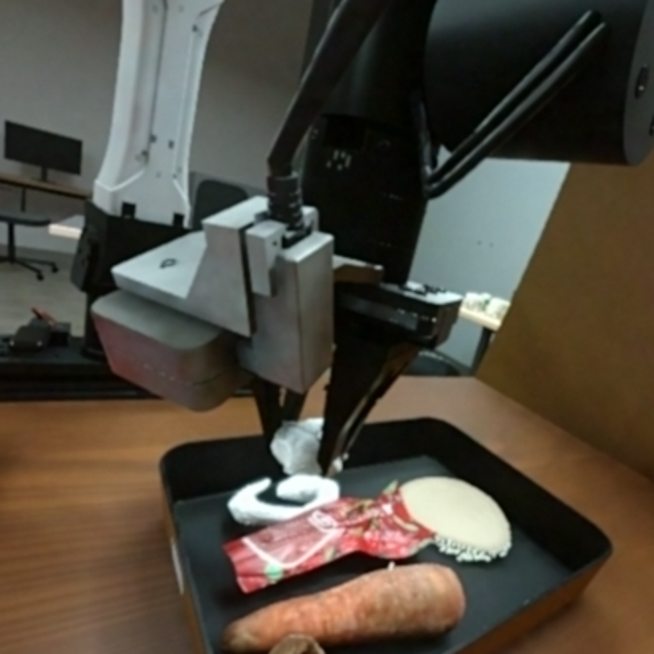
Input: Camera-wise, the cream round disc at [488, 527] or the orange brown carrot at [356, 603], which is closer?
Output: The orange brown carrot.
Input: How far into the scene is the point at [97, 318], counting from the camera?
Output: 11.4 cm.
Input: Which sits in front relative to the camera, the red wrapper at [388, 516] or the white crumpled tissue at [302, 457]?
Output: The white crumpled tissue.
Input: Judging from the image, how far is the orange brown carrot at [356, 603] from the red wrapper at [388, 516]?
Output: 8.0 cm.
Input: Which of the point at [440, 137] and the point at [634, 638] is at the front, depth-wise?
Output: The point at [440, 137].
